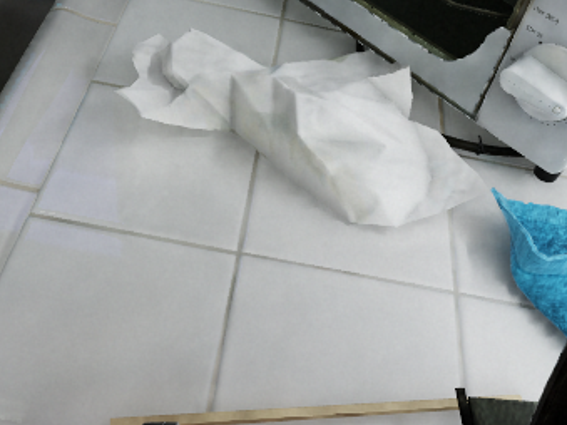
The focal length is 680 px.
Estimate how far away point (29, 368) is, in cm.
27.6
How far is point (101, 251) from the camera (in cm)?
31.9
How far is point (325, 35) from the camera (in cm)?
46.7
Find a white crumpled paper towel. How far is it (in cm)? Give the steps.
Pixel: (402, 169)
Edges: (175, 39), (480, 194)
Apparent size = √((480 − 175)² + (194 − 39)²) = 342 px
Real size ≈ 18.3 cm
Depth = focal length × real size ÷ apparent size = 680 × 18.3 ÷ 342 = 36.4 cm
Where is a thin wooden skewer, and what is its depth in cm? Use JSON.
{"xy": [240, 415], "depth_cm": 27.5}
